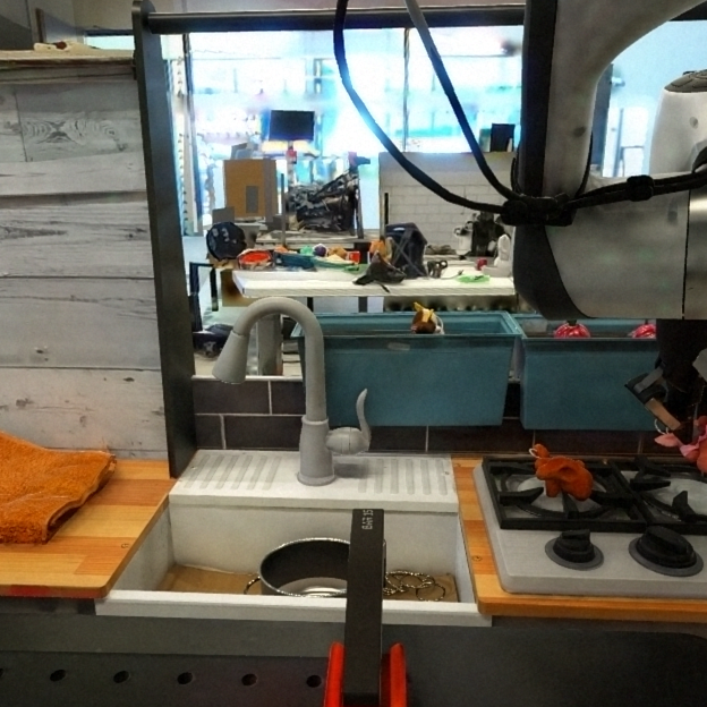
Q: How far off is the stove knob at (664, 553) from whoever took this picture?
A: approx. 0.54m
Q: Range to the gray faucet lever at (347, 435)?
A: approx. 0.71m
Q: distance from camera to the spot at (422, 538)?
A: approx. 0.70m
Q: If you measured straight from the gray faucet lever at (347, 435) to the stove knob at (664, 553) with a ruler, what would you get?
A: approx. 0.33m
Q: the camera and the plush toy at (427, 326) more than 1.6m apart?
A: no
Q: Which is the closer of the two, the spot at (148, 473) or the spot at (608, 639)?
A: the spot at (608, 639)
